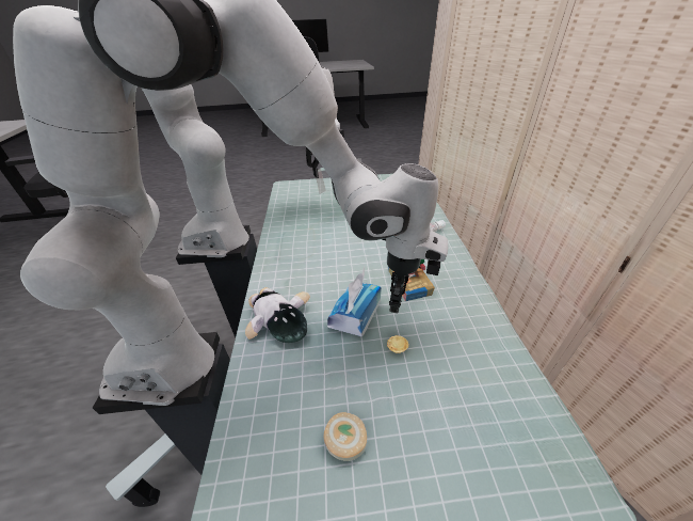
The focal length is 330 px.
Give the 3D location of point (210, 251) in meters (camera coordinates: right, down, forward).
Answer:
(-0.433, -0.025, 1.083)

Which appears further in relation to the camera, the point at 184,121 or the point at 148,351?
the point at 184,121

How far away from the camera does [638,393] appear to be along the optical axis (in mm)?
898

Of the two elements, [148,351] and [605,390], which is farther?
[605,390]

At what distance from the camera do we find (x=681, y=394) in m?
0.798

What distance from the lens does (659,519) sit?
93.8cm

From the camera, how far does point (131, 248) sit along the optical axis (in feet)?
1.713

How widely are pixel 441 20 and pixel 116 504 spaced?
2.359 metres

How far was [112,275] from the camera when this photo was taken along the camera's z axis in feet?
1.571

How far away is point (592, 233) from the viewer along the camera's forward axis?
92.8 cm

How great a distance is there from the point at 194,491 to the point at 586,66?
6.044 feet

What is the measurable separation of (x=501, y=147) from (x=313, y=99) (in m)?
1.034

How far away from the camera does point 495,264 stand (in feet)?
4.589

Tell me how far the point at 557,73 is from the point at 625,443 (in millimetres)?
1164

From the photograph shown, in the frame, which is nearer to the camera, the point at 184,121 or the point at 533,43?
the point at 184,121

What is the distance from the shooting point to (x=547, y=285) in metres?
1.124

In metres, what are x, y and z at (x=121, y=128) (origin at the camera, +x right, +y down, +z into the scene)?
(-0.277, -0.161, 0.428)
